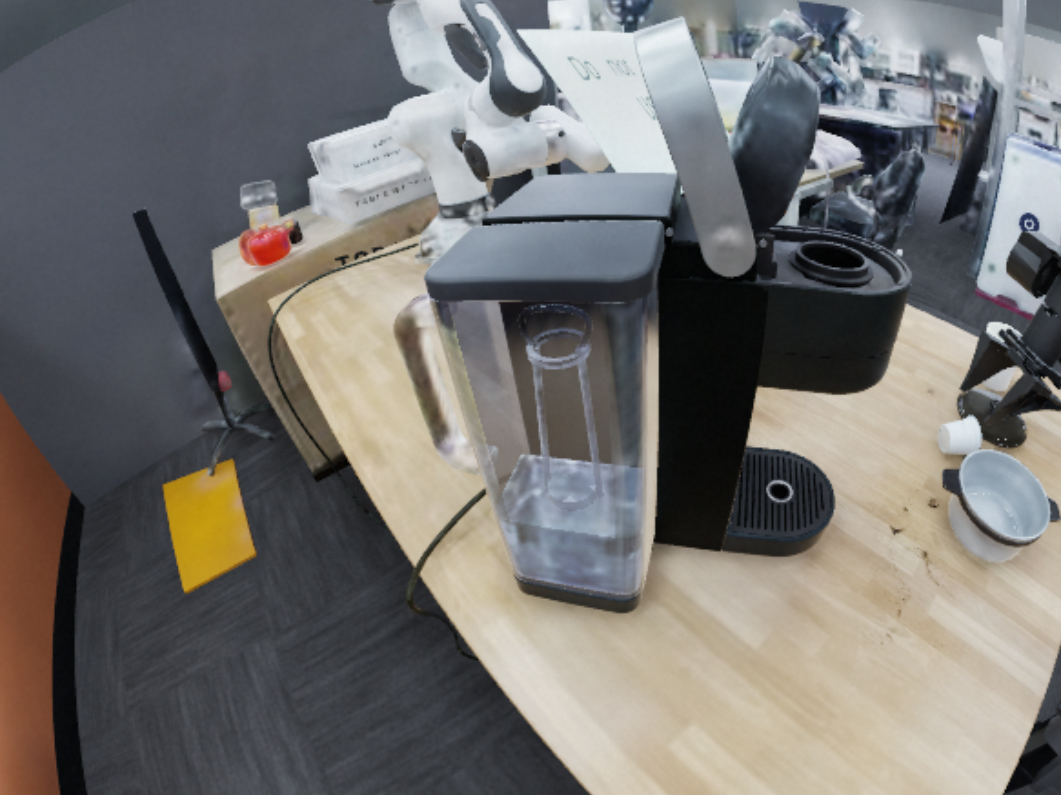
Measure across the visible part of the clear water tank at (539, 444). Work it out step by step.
Real span ≈ 16.0 cm
Opposite edges: (436, 450), (658, 438)
Span in pixels = √((658 − 436)² + (450 − 438)²) = 222 px
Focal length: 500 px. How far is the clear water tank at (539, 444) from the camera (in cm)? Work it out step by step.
Distance = focal length × real span ÷ span in pixels = 500 × 16.0 ÷ 222 = 36.0 cm
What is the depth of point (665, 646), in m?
0.374
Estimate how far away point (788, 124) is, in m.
0.217
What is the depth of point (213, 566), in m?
1.339
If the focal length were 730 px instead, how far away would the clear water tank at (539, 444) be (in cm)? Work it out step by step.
Distance = focal length × real span ÷ span in pixels = 730 × 16.0 ÷ 222 = 52.6 cm
